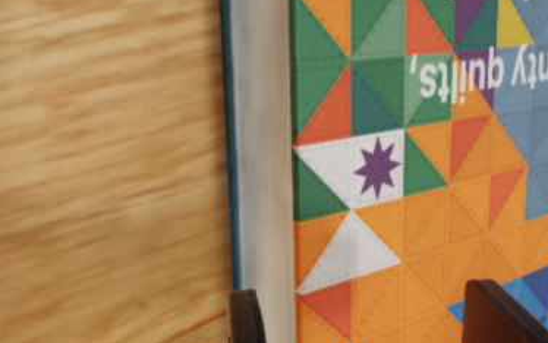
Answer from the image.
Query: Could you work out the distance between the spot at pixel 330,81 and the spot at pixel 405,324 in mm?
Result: approx 80 mm
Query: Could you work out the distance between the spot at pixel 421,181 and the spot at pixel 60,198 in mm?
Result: approx 101 mm
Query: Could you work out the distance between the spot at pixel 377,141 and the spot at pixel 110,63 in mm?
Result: approx 73 mm
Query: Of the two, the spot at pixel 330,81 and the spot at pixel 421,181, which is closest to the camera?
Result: Should be the spot at pixel 330,81.
